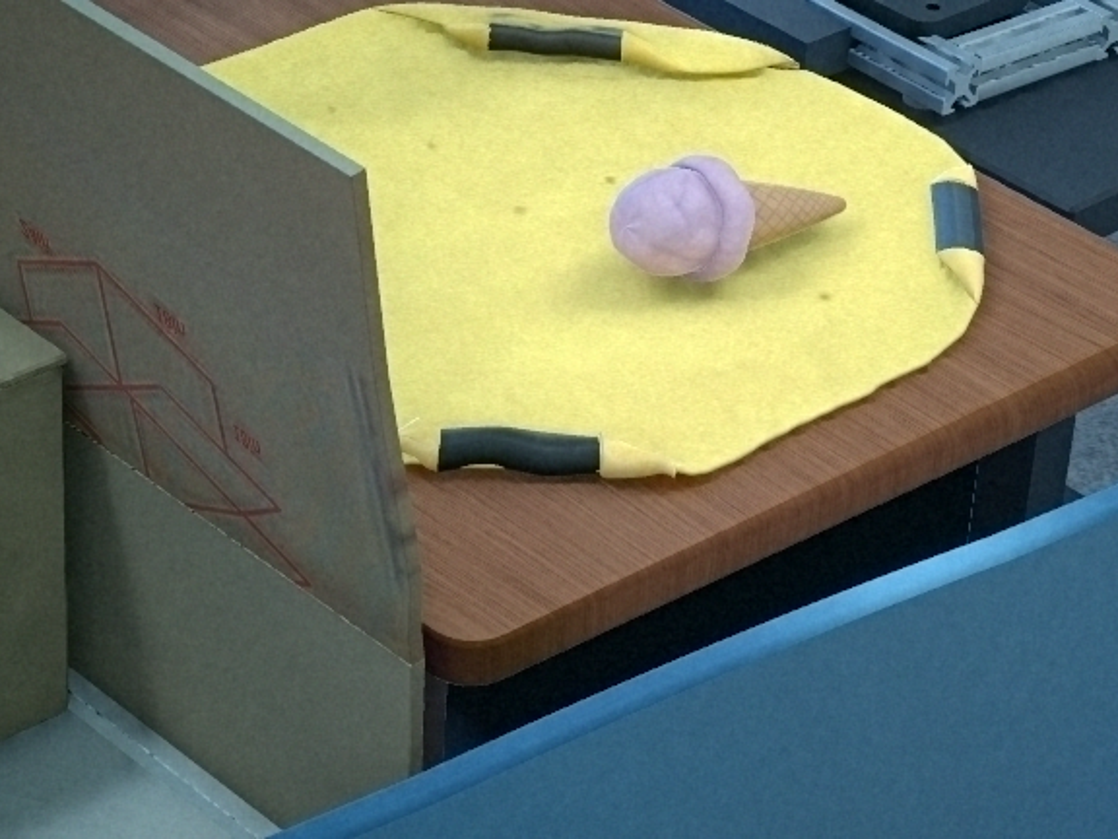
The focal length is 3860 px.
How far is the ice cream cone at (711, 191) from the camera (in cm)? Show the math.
True size ~ 3.7 cm
Edges: (692, 155), (745, 252)
Apparent size = sqrt((745 - 692)**2 + (252 - 155)**2) = 111 px
Depth = focal length * true size / apparent size = 3860 * 3.7 / 111 = 128.7 cm
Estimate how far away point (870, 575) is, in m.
2.054
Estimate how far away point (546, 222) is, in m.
1.298
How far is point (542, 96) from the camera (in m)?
1.374
